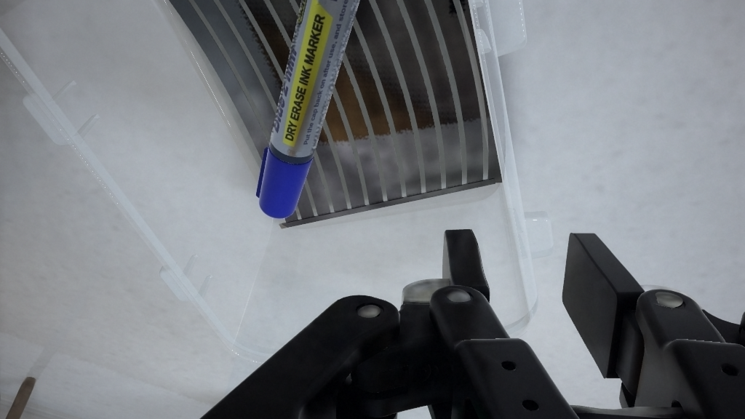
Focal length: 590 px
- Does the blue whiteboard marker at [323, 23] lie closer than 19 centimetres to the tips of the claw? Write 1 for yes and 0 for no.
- 1
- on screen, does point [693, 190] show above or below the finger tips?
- In the picture, point [693, 190] is above the finger tips.
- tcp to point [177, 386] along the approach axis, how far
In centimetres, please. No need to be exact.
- About 19 centimetres along the axis.
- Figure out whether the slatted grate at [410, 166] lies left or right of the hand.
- Left, I think.
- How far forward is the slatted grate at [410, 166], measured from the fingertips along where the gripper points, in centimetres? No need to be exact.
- 9 centimetres from the fingertips.
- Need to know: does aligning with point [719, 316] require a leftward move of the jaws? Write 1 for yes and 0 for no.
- 0
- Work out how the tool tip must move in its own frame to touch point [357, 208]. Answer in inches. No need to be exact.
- Go 2 inches left, 1 inch down and 4 inches forward.
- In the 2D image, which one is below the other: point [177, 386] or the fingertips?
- Point [177, 386] appears below the fingertips in the 2D image.
